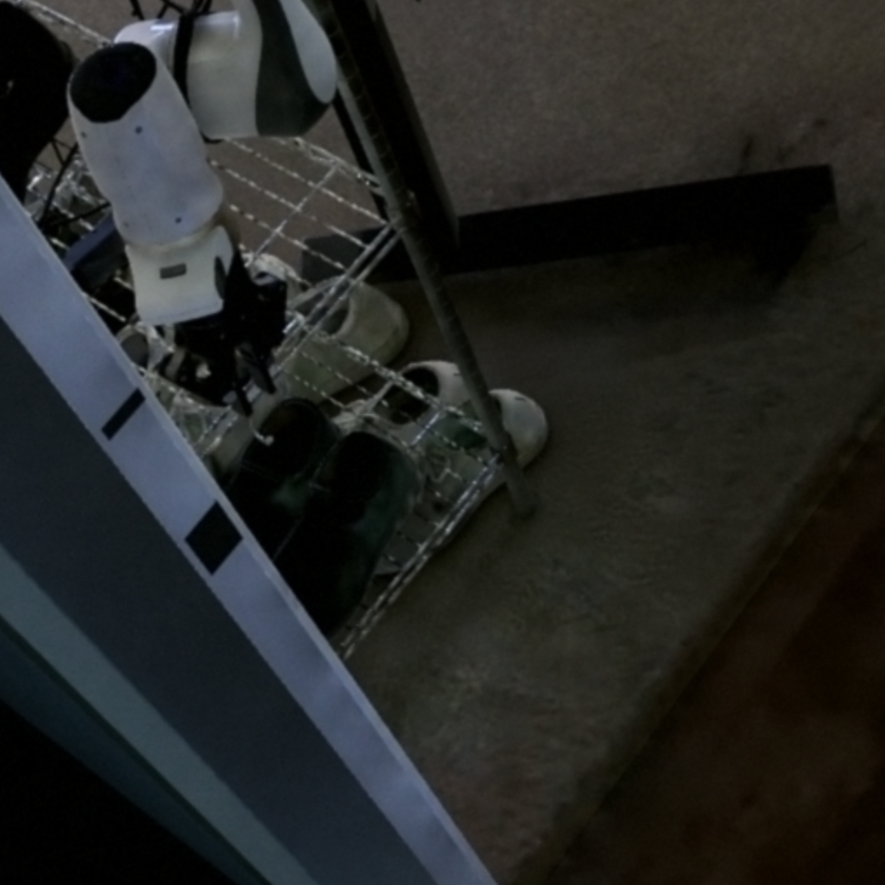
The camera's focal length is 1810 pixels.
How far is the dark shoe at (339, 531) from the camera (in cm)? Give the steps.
Actual size ≈ 10.2 cm
Edge pixels: (301, 511), (382, 554)
Size in the image = √((382 - 301)² + (554 - 511)²) = 92 px
Depth = focal length · actual size / size in the image = 1810 · 10.2 / 92 = 200.7 cm
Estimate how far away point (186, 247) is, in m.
1.376
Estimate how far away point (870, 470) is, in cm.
203.8
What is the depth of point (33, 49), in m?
1.779
